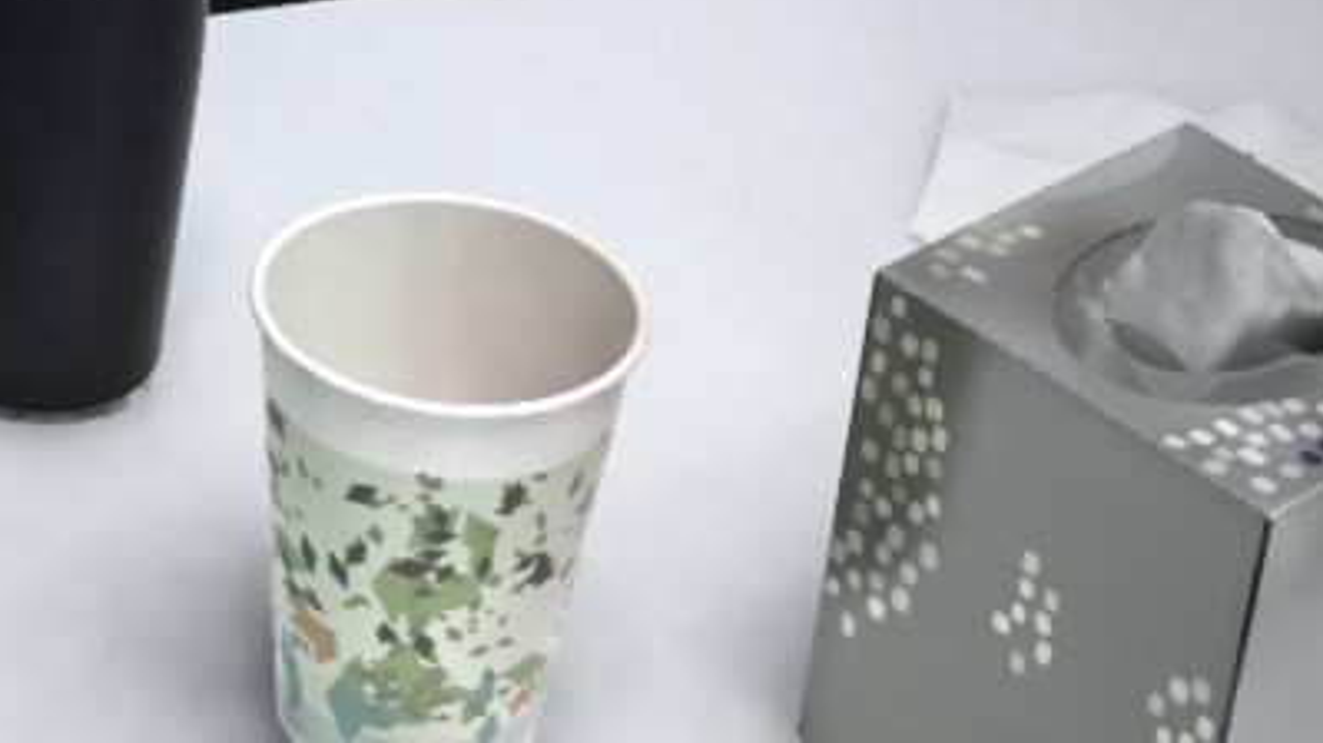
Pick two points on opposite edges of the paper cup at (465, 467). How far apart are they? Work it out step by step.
Real span ≈ 7.4 cm
Edge pixels: (268, 467), (603, 467)
Span in pixels = 603 - 268 = 335 px
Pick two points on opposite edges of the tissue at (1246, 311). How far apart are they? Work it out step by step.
Real span ≈ 4.6 cm
Edge pixels: (1135, 252), (1322, 352)
Span in pixels = √((1322 - 1135)² + (352 - 252)²) = 212 px
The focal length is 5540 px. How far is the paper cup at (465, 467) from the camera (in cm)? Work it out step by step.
Distance from the camera = focal length × real span / span in pixels = 5540 × 7.4 / 335 = 122.4 cm
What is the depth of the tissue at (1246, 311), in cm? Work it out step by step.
Distance from the camera = focal length × real span / span in pixels = 5540 × 4.6 / 212 = 120.2 cm
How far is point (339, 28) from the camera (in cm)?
153.6
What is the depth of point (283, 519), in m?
1.229
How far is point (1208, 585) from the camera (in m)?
1.166
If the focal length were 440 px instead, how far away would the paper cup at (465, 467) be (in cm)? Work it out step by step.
Distance from the camera = focal length × real span / span in pixels = 440 × 7.4 / 335 = 9.7 cm
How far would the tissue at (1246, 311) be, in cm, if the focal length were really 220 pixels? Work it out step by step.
Distance from the camera = focal length × real span / span in pixels = 220 × 4.6 / 212 = 4.8 cm
